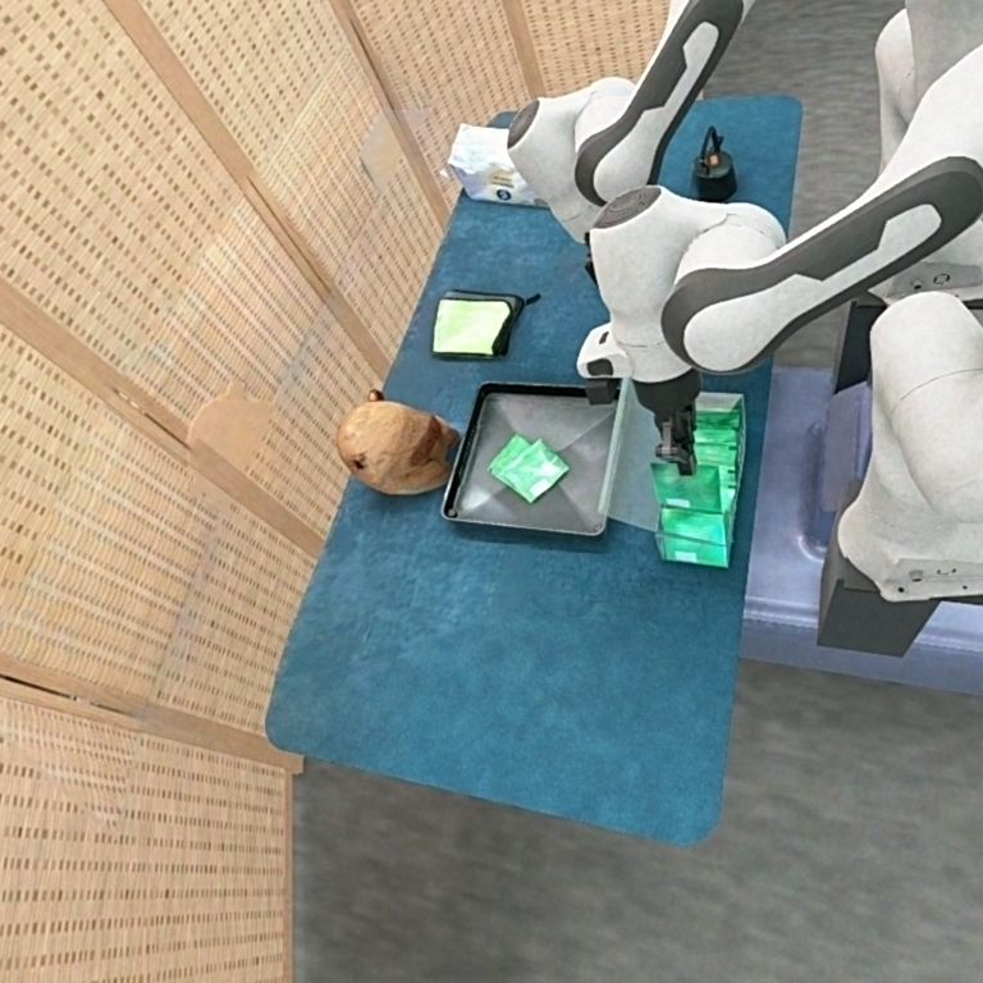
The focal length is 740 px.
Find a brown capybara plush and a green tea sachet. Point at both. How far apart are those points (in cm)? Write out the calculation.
Brown capybara plush: at (415, 465), depth ≈ 119.4 cm
Green tea sachet: at (704, 492), depth ≈ 92.6 cm
Gap in the image plane ≈ 41.7 cm
Depth gap = 119.4 - 92.6 = 26.8 cm
Total distance = √(gap in the image plane² + depth gap²) = √(41.7² + 26.8²) = 49.6 cm
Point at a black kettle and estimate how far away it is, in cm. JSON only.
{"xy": [727, 187], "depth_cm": 138.6}
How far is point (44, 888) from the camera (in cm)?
107.1
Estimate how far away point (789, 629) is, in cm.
136.0
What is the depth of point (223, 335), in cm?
151.1
